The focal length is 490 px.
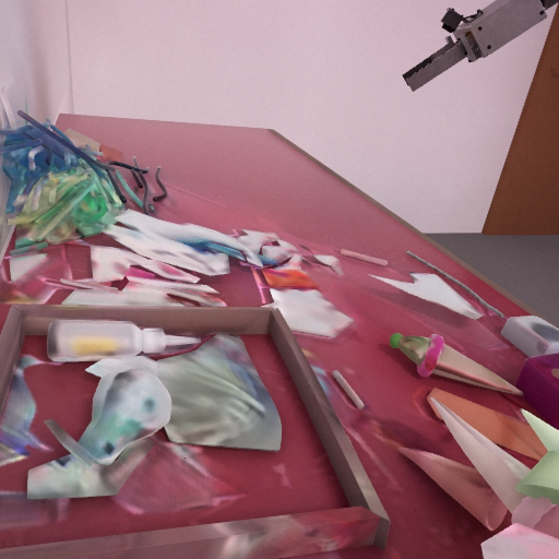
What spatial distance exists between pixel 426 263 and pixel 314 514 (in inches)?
17.70

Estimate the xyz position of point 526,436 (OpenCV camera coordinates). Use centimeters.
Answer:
(18.7, 11.8, 36.8)

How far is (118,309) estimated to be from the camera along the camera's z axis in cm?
41.2

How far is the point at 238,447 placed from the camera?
0.316 m

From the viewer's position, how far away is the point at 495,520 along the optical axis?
0.965 feet

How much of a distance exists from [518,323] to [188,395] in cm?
33.8

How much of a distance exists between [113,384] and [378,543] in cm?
18.3

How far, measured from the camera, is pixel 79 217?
0.598 meters

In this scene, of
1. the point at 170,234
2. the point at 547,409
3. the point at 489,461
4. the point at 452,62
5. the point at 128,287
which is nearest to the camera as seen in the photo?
the point at 489,461

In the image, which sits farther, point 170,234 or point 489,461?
point 170,234

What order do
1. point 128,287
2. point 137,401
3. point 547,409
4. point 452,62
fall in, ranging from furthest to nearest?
1. point 452,62
2. point 128,287
3. point 547,409
4. point 137,401

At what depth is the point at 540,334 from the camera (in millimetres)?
471

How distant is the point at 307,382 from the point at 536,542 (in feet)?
0.620

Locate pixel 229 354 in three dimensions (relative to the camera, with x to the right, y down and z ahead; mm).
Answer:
(-42, 63, 411)

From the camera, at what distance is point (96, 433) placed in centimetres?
28.8

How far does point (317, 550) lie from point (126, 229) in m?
0.408

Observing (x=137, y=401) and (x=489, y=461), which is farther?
(x=137, y=401)

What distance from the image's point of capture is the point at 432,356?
403mm

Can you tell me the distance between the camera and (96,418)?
0.978ft

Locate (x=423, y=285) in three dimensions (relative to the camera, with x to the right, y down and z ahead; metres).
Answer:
(0.160, 0.007, 0.542)

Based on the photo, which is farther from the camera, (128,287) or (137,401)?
(128,287)

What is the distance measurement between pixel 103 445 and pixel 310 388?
14.5cm

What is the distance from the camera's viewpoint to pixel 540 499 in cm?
23.7
